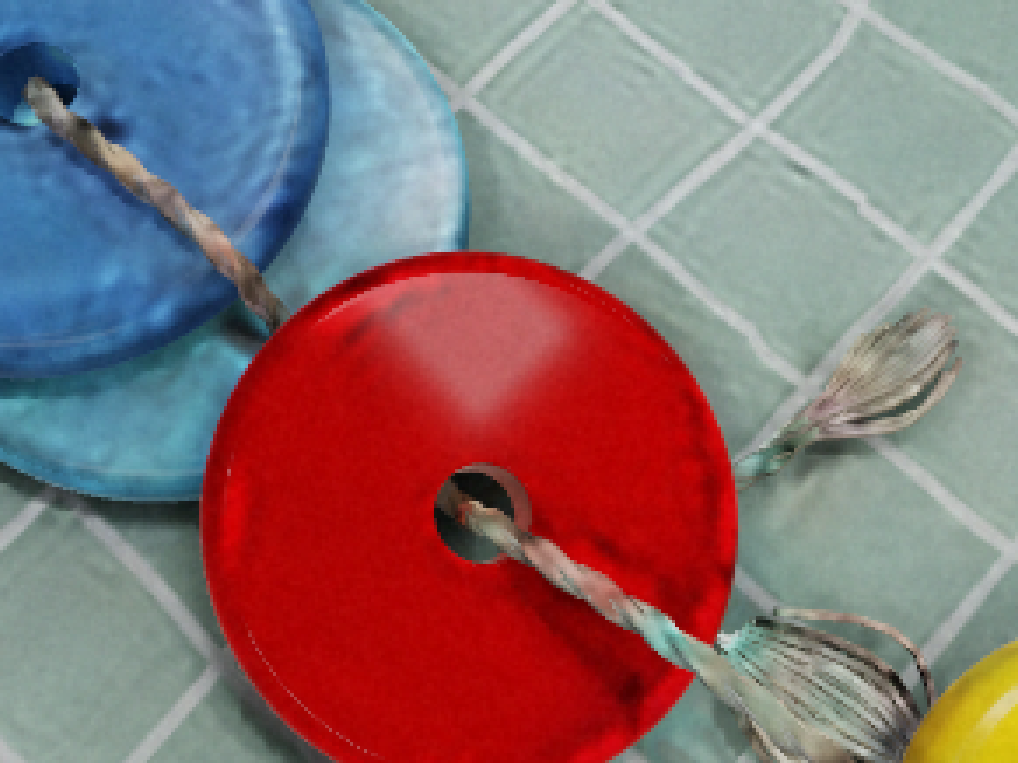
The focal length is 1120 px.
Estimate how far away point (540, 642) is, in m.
0.190
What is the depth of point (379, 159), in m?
0.220
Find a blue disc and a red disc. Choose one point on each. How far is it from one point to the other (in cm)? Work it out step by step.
Blue disc: at (141, 8), depth ~ 21.3 cm
Red disc: at (414, 362), depth ~ 19.4 cm
Gap across the image ~ 8.5 cm
Depth gap = 21.3 - 19.4 = 1.9 cm
Distance = sqrt(gap across the image**2 + depth gap**2) = sqrt(8.5**2 + 1.9**2) = 8.7 cm
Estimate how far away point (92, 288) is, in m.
0.196
